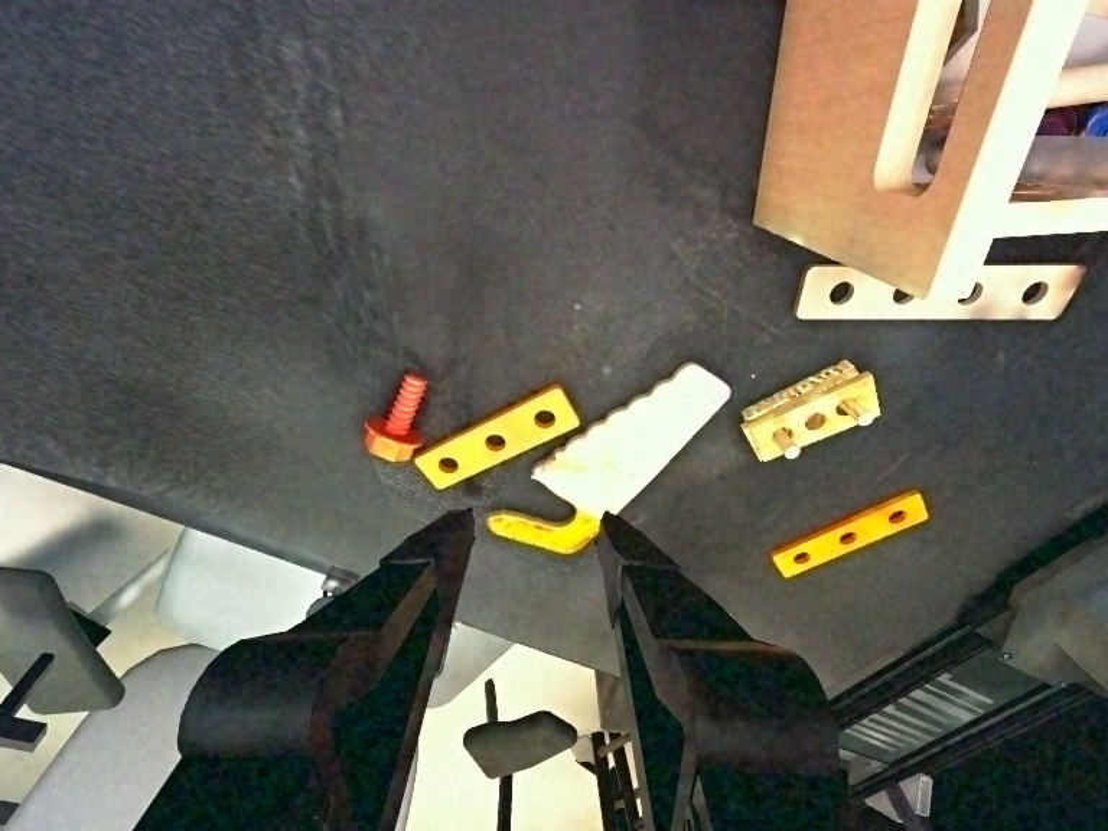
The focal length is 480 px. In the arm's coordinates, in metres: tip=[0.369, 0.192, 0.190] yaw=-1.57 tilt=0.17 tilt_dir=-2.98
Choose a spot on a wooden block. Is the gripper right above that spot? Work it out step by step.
Wooden block: at (856, 387)
Where the gripper would land: (537, 337)
Gap right in the picture ≈ 0.181 m
Gap up in the picture ≈ -0.024 m
Picture right, in the arm's axes = (cos(yaw), sin(yaw)) = (cos(-1.57), sin(-1.57)) = (0.001, -1.000)
Picture up, in the arm's axes = (-sin(yaw), cos(yaw)) = (1.000, 0.001)
Move = gap right * picture right + gap up * picture up = 0.181 * (0.001, -1.000) + (-0.024) * (1.000, 0.001) = (-0.024, -0.181) m
New position = tip + move = (0.369, 0.192) + (-0.024, -0.181) = (0.345, 0.011) m
Distance to move = sqrt((-0.024)^2 + (-0.181)^2) = 0.183 m
Lined up (within 0.02 m)? 0.183 >= 0.02, so no
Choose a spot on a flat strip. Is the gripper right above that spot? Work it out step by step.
Flat strip: at (482, 453)
Where the gripper would land: (537, 337)
Gap right in the picture ≈ -0.036 m
Gap up in the picture ≈ -0.077 m
Picture right, in the arm's axes = (cos(yaw), sin(yaw)) = (cos(-1.57), sin(-1.57)) = (0.001, -1.000)
Picture up, in the arm's axes = (-sin(yaw), cos(yaw)) = (1.000, 0.001)
Move = gap right * picture right + gap up * picture up = -0.036 * (0.001, -1.000) + (-0.077) * (1.000, 0.001) = (-0.077, 0.036) m
New position = tip + move = (0.369, 0.192) + (-0.077, 0.036) = (0.292, 0.228) m
Distance to move = sqrt((-0.077)^2 + 0.036^2) = 0.085 m
Lined up (within 0.02 m)? 0.085 >= 0.02, so no
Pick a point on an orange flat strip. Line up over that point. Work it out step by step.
Orange flat strip: at (912, 509)
Where the gripper would land: (537, 337)
Gap right in the picture ≈ 0.268 m
Gap up in the picture ≈ -0.133 m
Picture right, in the arm's axes = (cos(yaw), sin(yaw)) = (cos(-1.57), sin(-1.57)) = (0.001, -1.000)
Picture up, in the arm's axes = (-sin(yaw), cos(yaw)) = (1.000, 0.001)
Move = gap right * picture right + gap up * picture up = 0.268 * (0.001, -1.000) + (-0.133) * (1.000, 0.001) = (-0.133, -0.268) m
New position = tip + move = (0.369, 0.192) + (-0.133, -0.268) = (0.236, -0.076) m
Distance to move = sqrt((-0.133)^2 + (-0.268)^2) = 0.299 m
Lined up already (within 0.02 m)? 0.299 >= 0.02, so no
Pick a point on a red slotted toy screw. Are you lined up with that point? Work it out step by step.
Red slotted toy screw: at (397, 445)
Where the gripper would land: (537, 337)
Gap right in the picture ≈ -0.079 m
Gap up in the picture ≈ -0.051 m
Picture right, in the arm's axes = (cos(yaw), sin(yaw)) = (cos(-1.57), sin(-1.57)) = (0.001, -1.000)
Picture up, in the arm's axes = (-sin(yaw), cos(yaw)) = (1.000, 0.001)
Move = gap right * picture right + gap up * picture up = -0.079 * (0.001, -1.000) + (-0.051) * (1.000, 0.001) = (-0.051, 0.079) m
New position = tip + move = (0.369, 0.192) + (-0.051, 0.079) = (0.318, 0.271) m
Distance to move = sqrt((-0.051)^2 + 0.079^2) = 0.094 m
Lined up (within 0.02 m)? 0.094 >= 0.02, so no
